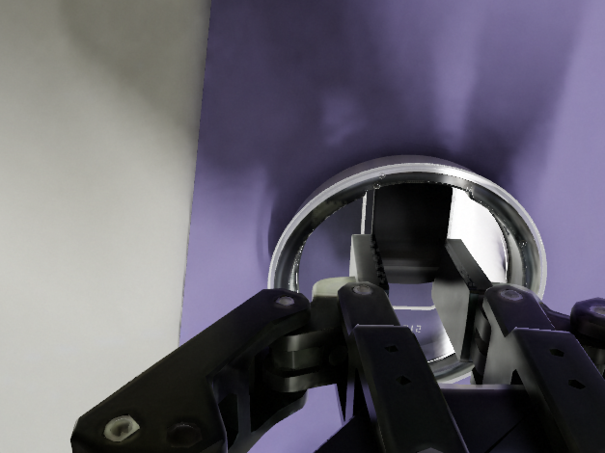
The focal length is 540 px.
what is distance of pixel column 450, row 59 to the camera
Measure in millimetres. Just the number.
150

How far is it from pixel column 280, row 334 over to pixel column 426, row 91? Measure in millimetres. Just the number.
84

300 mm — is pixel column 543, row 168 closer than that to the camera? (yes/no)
Yes.

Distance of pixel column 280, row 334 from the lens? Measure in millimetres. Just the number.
114

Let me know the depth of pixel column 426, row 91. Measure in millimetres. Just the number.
154

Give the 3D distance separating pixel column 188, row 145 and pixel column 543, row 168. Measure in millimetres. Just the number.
110

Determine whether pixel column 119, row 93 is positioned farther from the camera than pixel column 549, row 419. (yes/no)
Yes.

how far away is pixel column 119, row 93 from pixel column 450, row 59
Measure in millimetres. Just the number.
97

